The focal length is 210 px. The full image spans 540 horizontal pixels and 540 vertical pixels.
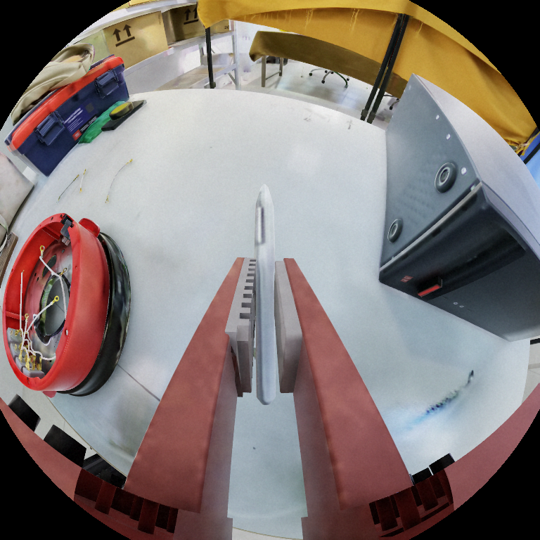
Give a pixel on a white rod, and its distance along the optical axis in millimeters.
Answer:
(267,234), 81 millimeters

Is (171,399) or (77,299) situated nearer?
(171,399)

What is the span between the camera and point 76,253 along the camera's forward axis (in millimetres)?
141

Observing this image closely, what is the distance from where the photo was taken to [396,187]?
0.233m

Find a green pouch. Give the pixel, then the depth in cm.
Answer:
(103, 119), 34.0 cm

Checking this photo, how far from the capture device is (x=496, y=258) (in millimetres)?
105

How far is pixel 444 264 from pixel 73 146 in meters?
0.822

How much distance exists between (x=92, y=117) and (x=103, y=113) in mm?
38

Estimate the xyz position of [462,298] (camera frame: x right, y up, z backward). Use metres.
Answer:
(0.221, -0.033, -0.167)

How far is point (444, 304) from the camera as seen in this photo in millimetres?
197

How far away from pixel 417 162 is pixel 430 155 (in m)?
0.032

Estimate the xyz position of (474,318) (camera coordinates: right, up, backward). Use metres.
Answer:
(0.288, -0.069, -0.187)

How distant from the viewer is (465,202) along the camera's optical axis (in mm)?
93

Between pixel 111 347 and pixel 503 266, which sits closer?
pixel 503 266

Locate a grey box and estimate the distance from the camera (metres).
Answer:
(446, 190), 0.118 metres

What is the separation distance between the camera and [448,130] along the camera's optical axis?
0.370 feet

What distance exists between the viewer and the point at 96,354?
0.149 m

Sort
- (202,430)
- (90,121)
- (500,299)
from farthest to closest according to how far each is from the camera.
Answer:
1. (90,121)
2. (500,299)
3. (202,430)

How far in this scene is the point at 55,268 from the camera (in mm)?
177

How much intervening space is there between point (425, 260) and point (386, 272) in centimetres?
5.7
